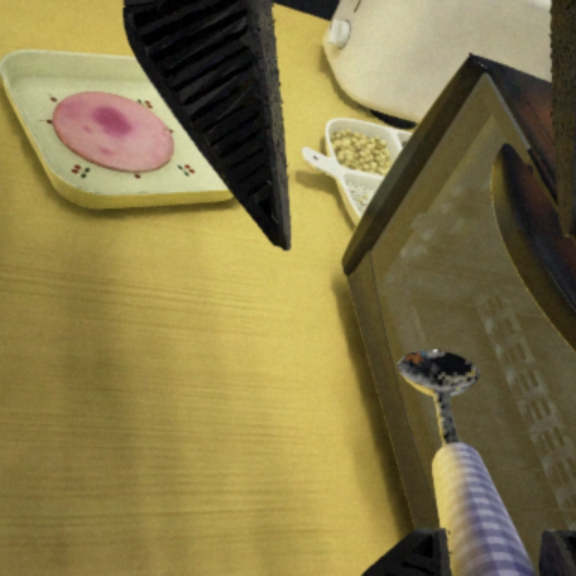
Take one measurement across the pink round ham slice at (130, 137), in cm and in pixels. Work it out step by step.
True size: about 8.5 cm
Edge pixels: (54, 112), (173, 152)
Size in pixels = sqrt((173 - 54)^2 + (152 - 112)^2) = 126 px
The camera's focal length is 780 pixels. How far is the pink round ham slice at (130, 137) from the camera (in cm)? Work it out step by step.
Depth = focal length * true size / size in pixels = 780 * 8.5 / 126 = 52.6 cm
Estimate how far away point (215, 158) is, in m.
0.157
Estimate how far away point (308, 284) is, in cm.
55.9
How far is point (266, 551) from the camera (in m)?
0.402
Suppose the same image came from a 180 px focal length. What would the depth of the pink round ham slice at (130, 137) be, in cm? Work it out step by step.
Depth = focal length * true size / size in pixels = 180 * 8.5 / 126 = 12.1 cm
